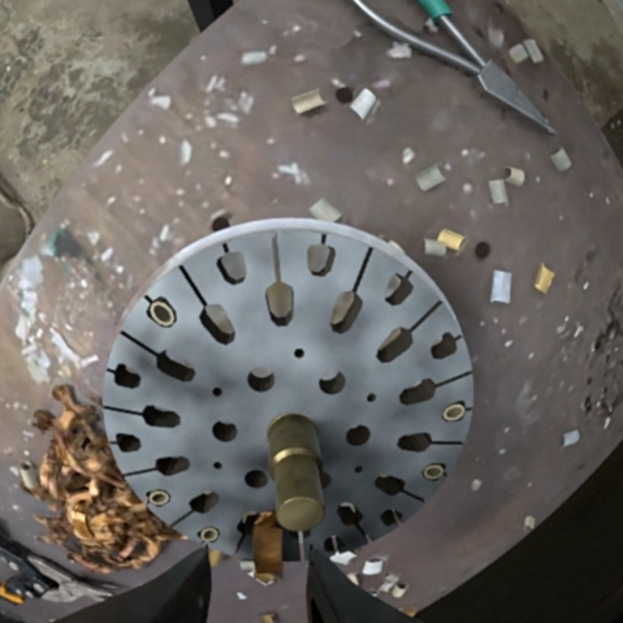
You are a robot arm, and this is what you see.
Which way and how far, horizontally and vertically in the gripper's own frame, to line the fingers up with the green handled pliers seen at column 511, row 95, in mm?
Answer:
right 142 mm; up 206 mm
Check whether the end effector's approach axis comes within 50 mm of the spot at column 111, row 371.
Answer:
nope
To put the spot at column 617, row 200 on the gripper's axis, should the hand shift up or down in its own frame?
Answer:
up
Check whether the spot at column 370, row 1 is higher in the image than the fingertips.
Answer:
yep
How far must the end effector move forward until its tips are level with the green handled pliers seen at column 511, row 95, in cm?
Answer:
about 6.4 cm
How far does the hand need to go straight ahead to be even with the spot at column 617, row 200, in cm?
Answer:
about 8.4 cm
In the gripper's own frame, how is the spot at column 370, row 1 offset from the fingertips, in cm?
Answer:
right 6.0 cm; up 25.8 cm; forward 6.4 cm
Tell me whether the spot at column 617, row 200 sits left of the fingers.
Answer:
nope
